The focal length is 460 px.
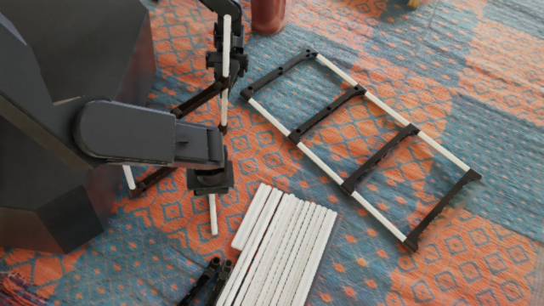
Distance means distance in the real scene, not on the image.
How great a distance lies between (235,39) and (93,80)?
13.32 inches

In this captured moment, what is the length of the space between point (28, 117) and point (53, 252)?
1.523 ft

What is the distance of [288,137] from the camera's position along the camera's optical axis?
1.215 metres

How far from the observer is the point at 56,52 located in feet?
3.245

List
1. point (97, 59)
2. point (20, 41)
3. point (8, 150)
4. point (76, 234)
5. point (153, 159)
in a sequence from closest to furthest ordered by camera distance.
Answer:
point (20, 41)
point (153, 159)
point (8, 150)
point (76, 234)
point (97, 59)

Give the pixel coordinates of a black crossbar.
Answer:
[223, 271]

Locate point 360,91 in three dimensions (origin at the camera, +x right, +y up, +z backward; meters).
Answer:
(0.257, 0.179, -1.336)

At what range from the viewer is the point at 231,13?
1.080m

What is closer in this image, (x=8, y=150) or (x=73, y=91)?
(x=8, y=150)

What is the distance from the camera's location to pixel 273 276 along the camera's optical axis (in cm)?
101.3

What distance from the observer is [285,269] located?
3.354ft

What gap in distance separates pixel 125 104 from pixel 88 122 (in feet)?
0.218

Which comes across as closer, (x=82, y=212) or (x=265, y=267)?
(x=82, y=212)

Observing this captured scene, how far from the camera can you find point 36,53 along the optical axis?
980mm

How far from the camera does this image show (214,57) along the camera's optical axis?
1079 millimetres

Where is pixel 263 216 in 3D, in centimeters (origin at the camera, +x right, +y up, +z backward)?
(-2.1, -14.9, -108.6)

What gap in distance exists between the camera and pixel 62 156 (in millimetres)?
667

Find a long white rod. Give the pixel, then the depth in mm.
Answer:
(269, 213), 1091 mm

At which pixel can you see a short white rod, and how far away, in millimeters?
(212, 205), 1084 millimeters

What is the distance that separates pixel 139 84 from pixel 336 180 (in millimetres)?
538
